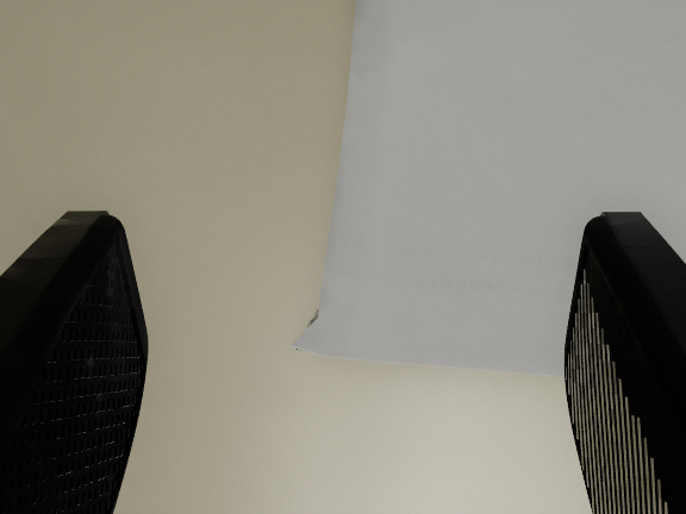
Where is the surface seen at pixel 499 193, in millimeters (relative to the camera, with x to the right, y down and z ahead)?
(24, -10, 144)

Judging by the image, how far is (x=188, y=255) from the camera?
0.518ft

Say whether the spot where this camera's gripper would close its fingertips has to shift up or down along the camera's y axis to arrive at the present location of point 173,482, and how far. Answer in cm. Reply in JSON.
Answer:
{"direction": "down", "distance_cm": 4.1}

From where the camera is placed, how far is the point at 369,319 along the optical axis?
0.526 ft

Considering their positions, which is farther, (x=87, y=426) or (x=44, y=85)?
(x=44, y=85)

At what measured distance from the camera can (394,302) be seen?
0.158 meters

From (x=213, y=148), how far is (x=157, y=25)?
0.067 ft

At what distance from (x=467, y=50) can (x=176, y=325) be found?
0.071 metres

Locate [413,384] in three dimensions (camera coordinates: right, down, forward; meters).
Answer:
(0.013, 0.023, 0.172)

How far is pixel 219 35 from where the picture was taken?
0.134 m

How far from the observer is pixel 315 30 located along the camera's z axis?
0.435ft

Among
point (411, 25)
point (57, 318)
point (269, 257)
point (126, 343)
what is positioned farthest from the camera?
point (269, 257)

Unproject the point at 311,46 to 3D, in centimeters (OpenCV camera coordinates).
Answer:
(-0.4, -3.0, 13.4)

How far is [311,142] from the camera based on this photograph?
14.3 cm

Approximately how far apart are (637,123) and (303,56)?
49 mm

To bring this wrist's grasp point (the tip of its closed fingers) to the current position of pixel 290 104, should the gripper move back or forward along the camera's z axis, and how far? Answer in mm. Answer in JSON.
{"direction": "forward", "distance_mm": 33}

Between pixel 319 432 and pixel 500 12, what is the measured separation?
89 mm

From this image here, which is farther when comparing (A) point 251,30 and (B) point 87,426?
(A) point 251,30

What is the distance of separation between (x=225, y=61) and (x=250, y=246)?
33mm

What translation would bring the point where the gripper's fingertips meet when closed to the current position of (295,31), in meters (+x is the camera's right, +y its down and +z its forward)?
(-0.008, -0.035, 0.026)

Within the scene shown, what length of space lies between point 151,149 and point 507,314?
0.063m

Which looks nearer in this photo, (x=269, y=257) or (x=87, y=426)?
(x=87, y=426)

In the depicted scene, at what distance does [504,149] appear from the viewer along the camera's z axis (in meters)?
0.139

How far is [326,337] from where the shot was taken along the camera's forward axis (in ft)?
0.540

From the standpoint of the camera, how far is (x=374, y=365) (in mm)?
170

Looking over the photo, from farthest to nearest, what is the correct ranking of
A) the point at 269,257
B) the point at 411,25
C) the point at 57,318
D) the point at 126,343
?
the point at 269,257, the point at 411,25, the point at 126,343, the point at 57,318

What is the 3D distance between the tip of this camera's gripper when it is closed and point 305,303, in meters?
0.056
